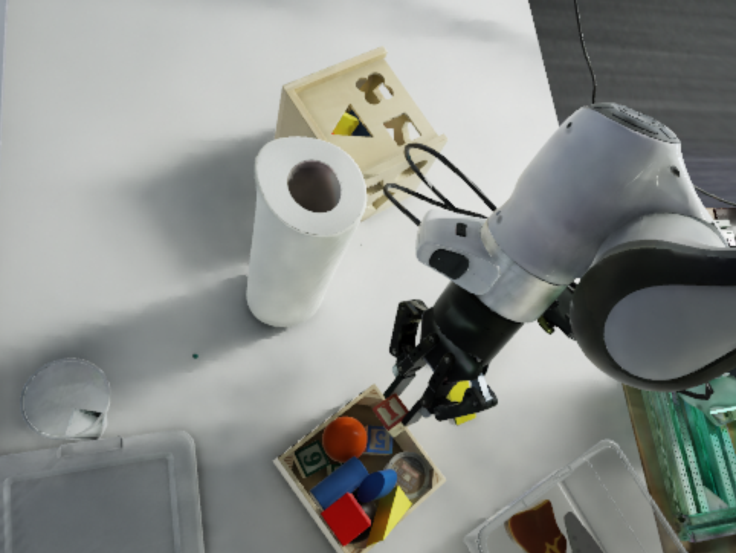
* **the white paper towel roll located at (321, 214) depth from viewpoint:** 19 in
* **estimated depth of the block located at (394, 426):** 24 in
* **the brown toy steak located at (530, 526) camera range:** 27 in
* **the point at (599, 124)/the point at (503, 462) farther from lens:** The point at (503, 462)
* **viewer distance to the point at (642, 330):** 14 in
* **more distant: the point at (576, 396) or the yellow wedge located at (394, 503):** The point at (576, 396)
